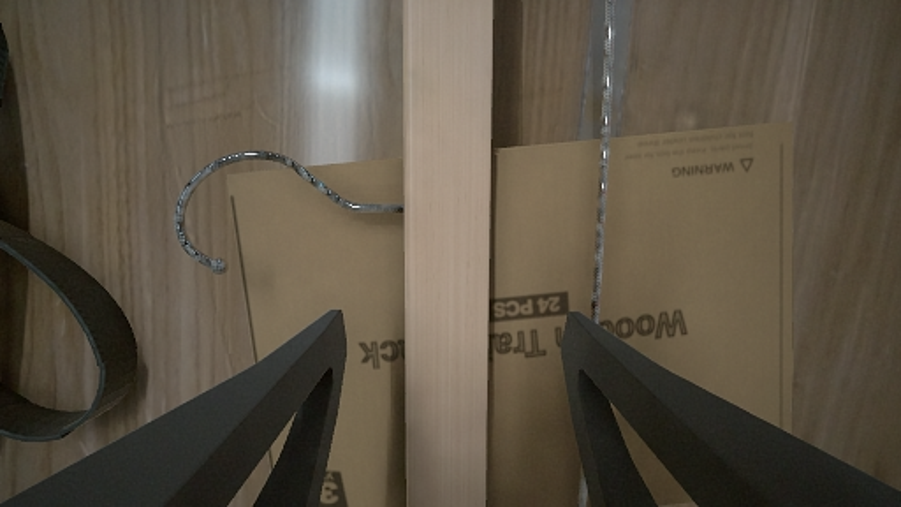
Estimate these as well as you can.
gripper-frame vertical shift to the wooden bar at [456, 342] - Down by 2.2cm
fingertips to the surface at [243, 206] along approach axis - 4.9cm
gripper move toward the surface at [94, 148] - Left by 17.5cm; up by 1.0cm; forward by 12.1cm
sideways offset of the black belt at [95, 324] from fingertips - Left by 16.8cm
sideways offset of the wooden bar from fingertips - Right by 0.1cm
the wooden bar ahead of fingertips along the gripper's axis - 1.8cm
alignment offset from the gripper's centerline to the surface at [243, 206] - Left by 7.2cm; up by 1.2cm
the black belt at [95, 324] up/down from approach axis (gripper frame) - Down by 5.8cm
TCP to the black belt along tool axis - 7.0cm
